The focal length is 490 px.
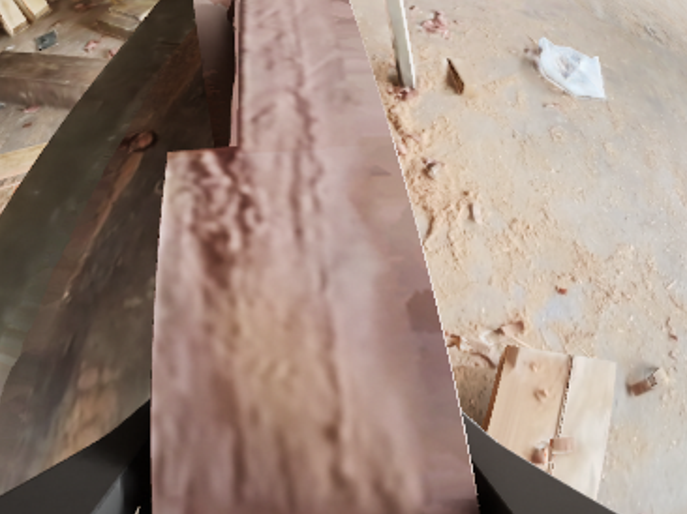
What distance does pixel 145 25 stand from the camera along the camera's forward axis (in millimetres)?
393

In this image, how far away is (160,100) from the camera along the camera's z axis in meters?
0.342

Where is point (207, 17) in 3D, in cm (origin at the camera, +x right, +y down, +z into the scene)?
(-4.0, -7.1, 12.9)

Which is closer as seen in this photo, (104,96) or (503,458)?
(503,458)

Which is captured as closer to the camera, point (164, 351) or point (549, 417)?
point (164, 351)

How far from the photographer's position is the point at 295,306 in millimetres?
75

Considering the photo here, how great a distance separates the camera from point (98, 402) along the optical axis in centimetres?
22.7

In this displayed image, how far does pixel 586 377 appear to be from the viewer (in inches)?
23.36

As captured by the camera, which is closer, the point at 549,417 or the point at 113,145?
the point at 113,145

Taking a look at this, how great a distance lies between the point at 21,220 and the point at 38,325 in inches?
3.23

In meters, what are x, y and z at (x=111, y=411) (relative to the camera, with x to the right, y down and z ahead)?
(-0.119, 0.083, 0.226)

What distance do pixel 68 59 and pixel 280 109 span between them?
3.380 ft

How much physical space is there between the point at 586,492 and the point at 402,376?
1.980 ft

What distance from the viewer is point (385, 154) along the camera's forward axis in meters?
0.093

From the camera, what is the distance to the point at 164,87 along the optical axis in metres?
0.350

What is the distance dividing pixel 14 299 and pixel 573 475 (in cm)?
61.4

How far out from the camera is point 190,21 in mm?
399
